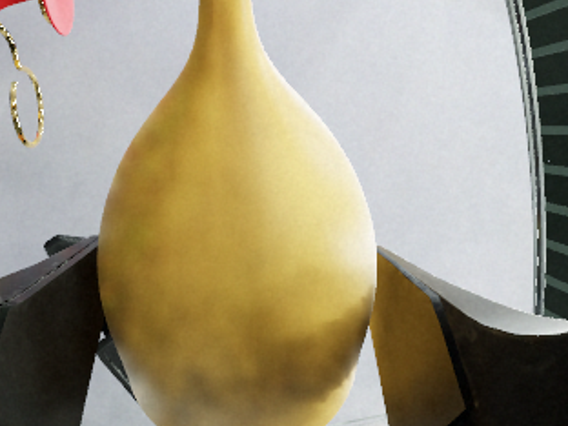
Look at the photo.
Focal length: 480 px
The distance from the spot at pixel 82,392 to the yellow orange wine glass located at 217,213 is three inches.
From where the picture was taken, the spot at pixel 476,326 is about three inches away.
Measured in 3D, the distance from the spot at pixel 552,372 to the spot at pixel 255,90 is three inches.
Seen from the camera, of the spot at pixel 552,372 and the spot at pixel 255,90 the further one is the spot at pixel 255,90.
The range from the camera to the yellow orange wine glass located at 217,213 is three inches.
